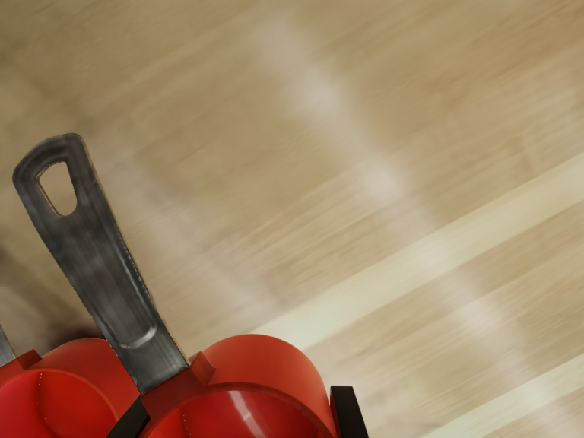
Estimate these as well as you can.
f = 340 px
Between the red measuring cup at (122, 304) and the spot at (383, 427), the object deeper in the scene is the spot at (383, 427).
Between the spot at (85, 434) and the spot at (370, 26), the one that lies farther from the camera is the spot at (85, 434).
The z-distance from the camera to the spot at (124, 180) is 14.9 centimetres.
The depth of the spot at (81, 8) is 12.8 centimetres.
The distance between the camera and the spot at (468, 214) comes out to 17.7 centimetres.
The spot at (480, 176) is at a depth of 17.1 centimetres.
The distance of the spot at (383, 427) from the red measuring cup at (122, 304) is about 20.4 centimetres.
